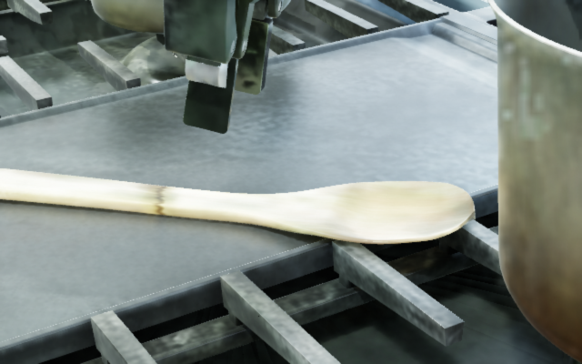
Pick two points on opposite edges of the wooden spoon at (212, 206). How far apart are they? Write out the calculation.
Actual span ≈ 22.8 cm
Edge pixels: (17, 201), (474, 214)
Span in the image = √((474 - 17)² + (214 - 201)²) = 457 px
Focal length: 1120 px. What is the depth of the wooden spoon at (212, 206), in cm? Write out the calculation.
Distance from the camera = focal length × actual span / span in the image = 1120 × 22.8 / 457 = 55.9 cm
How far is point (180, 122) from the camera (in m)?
0.654
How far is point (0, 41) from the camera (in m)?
0.772
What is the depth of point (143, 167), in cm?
60.0
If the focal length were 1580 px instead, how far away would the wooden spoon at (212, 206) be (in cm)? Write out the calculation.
Distance from the camera = focal length × actual span / span in the image = 1580 × 22.8 / 457 = 78.8 cm
